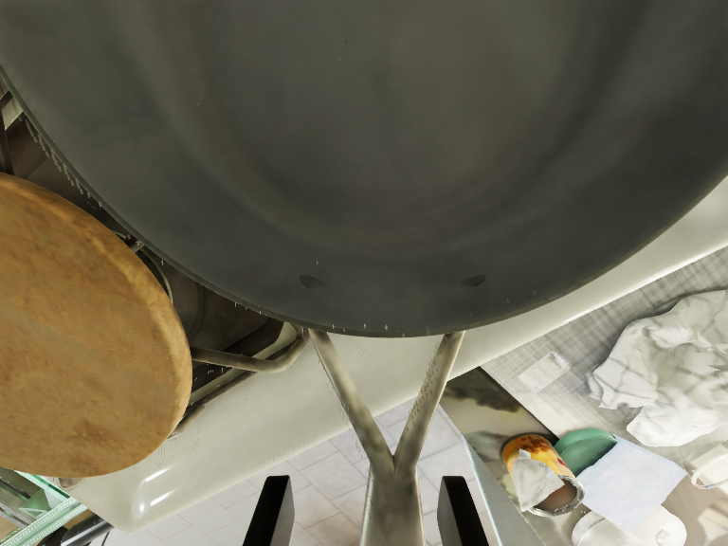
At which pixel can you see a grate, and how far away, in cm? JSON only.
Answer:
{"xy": [215, 356], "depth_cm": 14.3}

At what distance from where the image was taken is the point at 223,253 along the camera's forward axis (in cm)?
8.8

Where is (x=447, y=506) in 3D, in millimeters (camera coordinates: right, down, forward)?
(25, 69, 74)

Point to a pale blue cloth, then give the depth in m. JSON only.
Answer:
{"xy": [629, 475], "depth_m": 0.405}

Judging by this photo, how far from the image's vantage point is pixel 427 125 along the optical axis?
0.100 meters

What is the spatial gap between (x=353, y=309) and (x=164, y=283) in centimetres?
17.2

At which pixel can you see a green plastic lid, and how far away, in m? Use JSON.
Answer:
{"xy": [594, 446], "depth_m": 0.396}

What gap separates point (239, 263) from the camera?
89 mm

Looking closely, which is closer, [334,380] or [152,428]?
[334,380]

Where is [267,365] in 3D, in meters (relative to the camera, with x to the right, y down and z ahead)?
(-0.055, 0.053, 0.145)

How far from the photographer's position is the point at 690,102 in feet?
0.247

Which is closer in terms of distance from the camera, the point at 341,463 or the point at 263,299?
the point at 263,299

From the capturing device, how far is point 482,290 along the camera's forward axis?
0.090 metres

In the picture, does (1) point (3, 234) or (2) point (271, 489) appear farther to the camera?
(1) point (3, 234)

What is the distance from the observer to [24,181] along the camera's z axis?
4.34 inches

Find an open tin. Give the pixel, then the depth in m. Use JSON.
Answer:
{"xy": [527, 468], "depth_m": 0.370}

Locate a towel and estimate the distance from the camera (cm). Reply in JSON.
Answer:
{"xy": [689, 368], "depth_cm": 31.7}

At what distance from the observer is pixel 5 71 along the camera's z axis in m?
0.062

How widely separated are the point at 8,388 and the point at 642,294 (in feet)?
1.929

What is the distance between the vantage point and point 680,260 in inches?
5.54

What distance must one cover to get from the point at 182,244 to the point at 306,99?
7.1cm

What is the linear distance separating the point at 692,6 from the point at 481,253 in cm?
9.2
